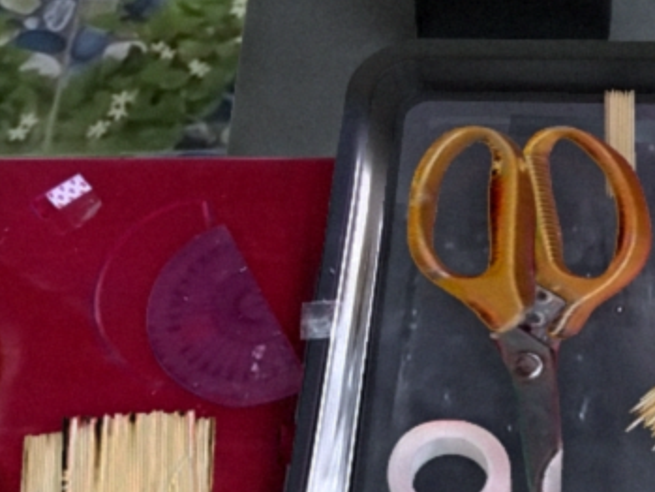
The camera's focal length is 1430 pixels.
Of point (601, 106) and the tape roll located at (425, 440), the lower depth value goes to the tape roll located at (425, 440).
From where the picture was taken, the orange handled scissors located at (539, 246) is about 642 millimeters away.
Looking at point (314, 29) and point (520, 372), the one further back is point (314, 29).
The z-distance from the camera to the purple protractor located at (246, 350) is 640 millimeters.
